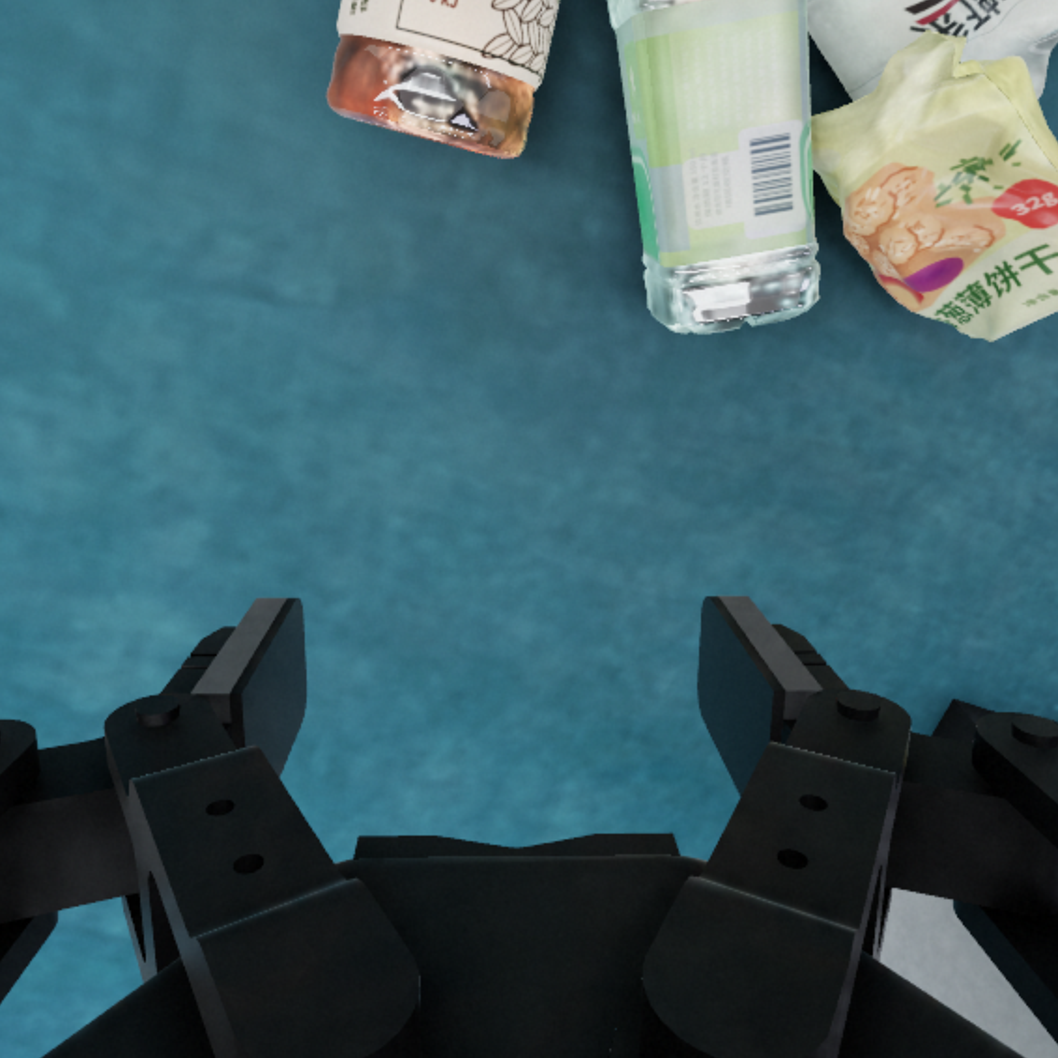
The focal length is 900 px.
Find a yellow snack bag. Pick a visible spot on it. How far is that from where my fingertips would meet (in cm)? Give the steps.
Where the fingertips would meet: pixel (503, 649), depth ≈ 15.4 cm
Yellow snack bag: pixel (937, 152), depth ≈ 27.1 cm
Forward = object depth − fingertip depth = 27.1 − 15.4 = 11.7 cm
Right of the fingertips ≈ 13.1 cm
Down from the fingertips ≈ -12.6 cm
Distance = √(forward² + right² + down²) = √(11.7² + 13.1² + (-12.6)²) = 21.6 cm
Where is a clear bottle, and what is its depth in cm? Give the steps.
Location: (743, 146)
Edges: (624, 94), (809, 89)
Apparent size = √((809 − 624)² + (94 − 89)²) = 185 px
Actual size ≈ 6.0 cm
Depth = focal length × actual size / apparent size = 900 × 6.0 / 185 = 29.2 cm
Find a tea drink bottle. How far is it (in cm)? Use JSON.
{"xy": [419, 49], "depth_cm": 26.1}
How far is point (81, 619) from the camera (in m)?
0.391
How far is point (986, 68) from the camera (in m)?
0.260
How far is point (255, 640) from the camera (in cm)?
13.0
